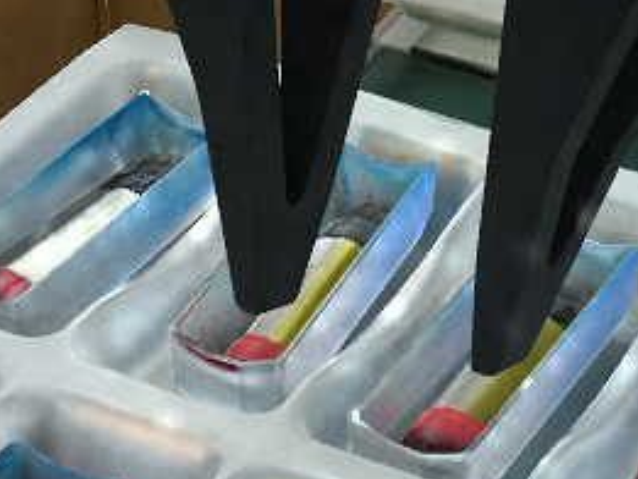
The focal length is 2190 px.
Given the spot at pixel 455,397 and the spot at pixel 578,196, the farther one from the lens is the spot at pixel 455,397.
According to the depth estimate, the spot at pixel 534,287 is 11 inches from the camera.
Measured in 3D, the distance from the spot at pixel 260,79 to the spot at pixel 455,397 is 6 inches.
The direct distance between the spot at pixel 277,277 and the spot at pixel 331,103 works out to 1 inch.
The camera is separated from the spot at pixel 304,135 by 12 inches.
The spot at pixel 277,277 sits 12 inches from the camera.
